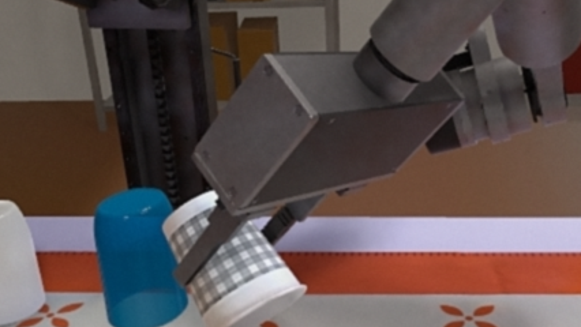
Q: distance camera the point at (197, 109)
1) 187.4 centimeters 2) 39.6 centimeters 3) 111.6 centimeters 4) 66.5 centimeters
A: 3) 111.6 centimeters
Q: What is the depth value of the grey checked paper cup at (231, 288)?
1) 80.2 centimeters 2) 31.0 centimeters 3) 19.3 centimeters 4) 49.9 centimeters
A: 4) 49.9 centimeters
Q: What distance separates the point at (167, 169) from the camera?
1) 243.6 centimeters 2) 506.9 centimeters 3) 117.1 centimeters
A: 3) 117.1 centimeters
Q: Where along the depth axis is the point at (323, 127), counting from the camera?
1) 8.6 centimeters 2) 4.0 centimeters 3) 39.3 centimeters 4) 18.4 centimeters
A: 3) 39.3 centimeters
